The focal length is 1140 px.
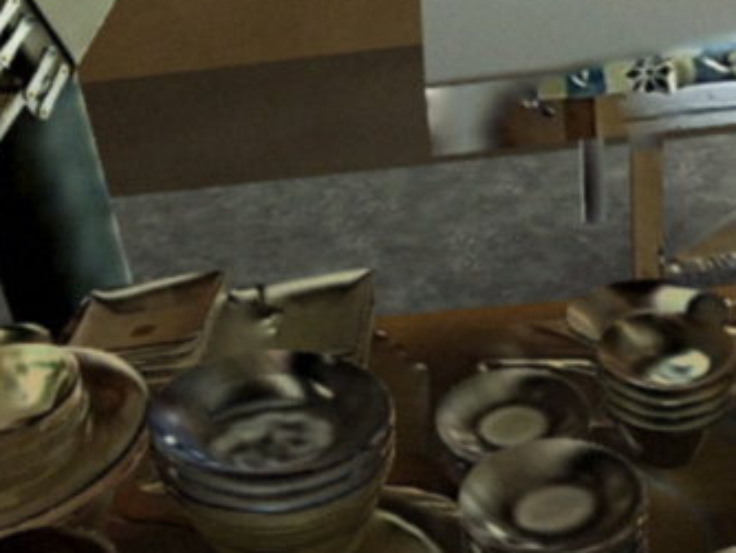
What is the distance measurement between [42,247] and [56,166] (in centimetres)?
10.0

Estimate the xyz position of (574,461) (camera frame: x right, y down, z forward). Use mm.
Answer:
(112, 101, 624)

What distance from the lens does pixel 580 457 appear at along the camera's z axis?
624 mm

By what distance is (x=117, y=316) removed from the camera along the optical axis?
85.4cm

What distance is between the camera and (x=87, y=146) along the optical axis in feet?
4.28

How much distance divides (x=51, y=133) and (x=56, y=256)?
148 mm

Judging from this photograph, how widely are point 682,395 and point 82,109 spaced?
0.85 metres

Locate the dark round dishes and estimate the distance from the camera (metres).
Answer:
[274, 421], 0.663 metres

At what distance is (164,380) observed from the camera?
2.618 ft

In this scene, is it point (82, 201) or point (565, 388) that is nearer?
point (565, 388)

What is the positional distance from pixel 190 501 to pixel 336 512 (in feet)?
0.26

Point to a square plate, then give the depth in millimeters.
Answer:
(120,322), 844 millimeters

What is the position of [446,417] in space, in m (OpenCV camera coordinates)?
(0.049, 0.088, 0.711)

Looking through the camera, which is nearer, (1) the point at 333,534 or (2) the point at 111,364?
(1) the point at 333,534

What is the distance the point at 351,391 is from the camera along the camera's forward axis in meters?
0.67

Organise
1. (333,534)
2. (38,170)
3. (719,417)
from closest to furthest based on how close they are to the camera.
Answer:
(333,534)
(719,417)
(38,170)

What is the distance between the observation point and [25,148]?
1244 mm

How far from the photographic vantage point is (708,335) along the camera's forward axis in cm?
69.4

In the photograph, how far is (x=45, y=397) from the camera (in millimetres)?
691
